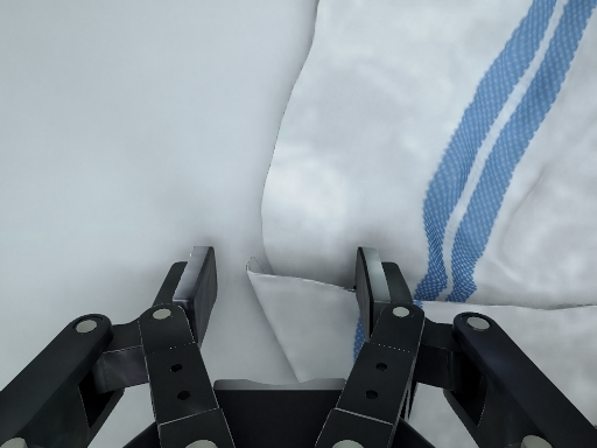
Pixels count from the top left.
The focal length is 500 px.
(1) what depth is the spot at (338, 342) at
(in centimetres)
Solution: 20
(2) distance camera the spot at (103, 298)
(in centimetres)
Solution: 20
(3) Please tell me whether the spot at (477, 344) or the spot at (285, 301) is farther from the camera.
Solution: spot at (285, 301)
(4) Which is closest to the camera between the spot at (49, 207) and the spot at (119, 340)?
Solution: spot at (119, 340)
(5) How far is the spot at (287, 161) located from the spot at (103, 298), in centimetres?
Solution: 10
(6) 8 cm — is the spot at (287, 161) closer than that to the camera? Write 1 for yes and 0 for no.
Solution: 0
